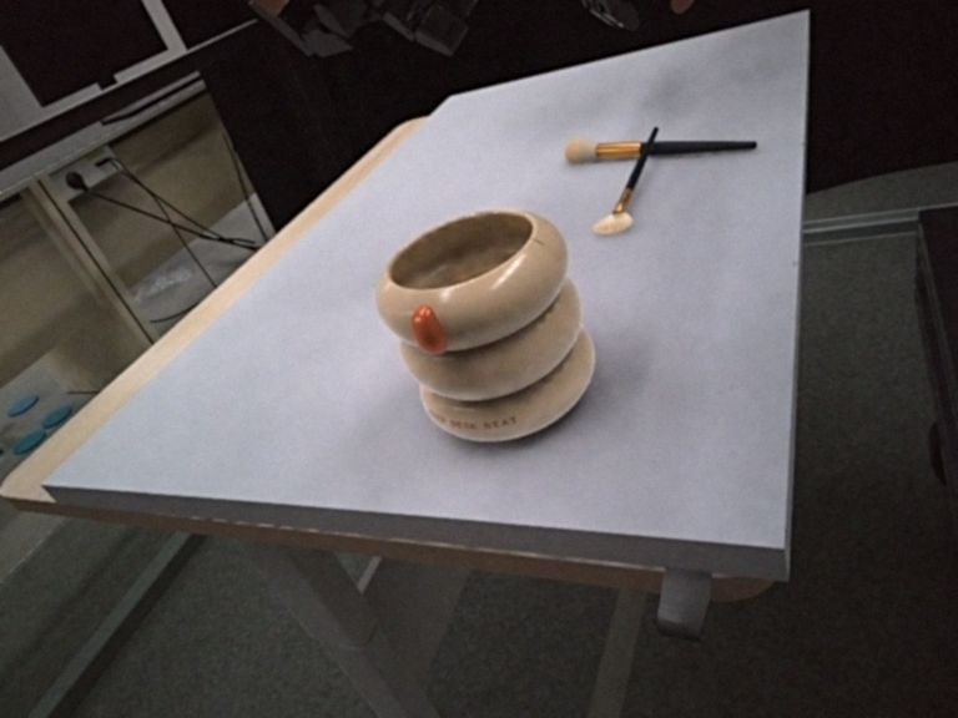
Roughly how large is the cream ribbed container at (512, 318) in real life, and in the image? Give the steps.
True span ≈ 13.3 cm
Opposite edges: (444, 221), (544, 426)
Apparent span = sqrt((544 - 444)^2 + (426 - 221)^2) = 228 px
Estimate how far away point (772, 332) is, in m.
0.383
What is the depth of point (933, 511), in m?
0.958
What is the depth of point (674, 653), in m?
0.914
